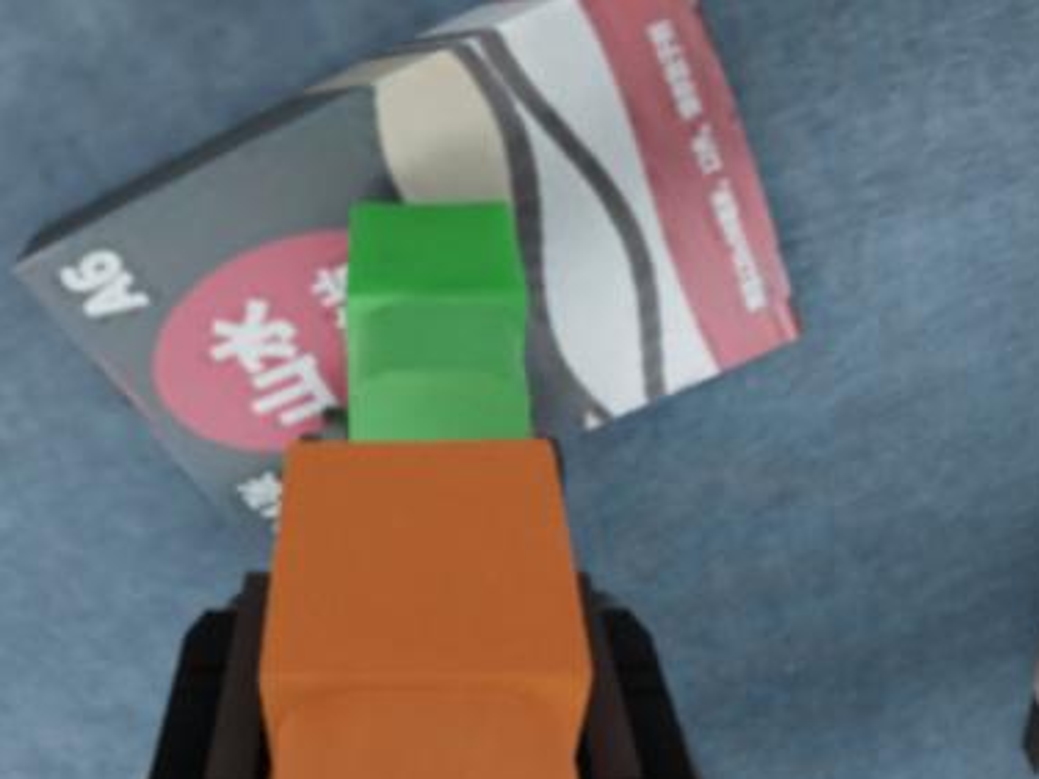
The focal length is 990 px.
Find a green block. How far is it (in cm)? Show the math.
Location: (454, 319)
Edges: (346, 324), (524, 320)
Size in pixels = sqrt((524 - 346)**2 + (324 - 320)**2) = 178 px
Real size ~ 3.1 cm
Distance from the camera = focal length * real size / size in pixels = 990 * 3.1 / 178 = 17.2 cm
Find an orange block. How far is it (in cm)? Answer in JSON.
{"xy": [382, 749], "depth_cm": 8.0}
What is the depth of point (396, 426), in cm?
15.7
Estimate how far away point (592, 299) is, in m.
0.214
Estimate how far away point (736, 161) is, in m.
0.196
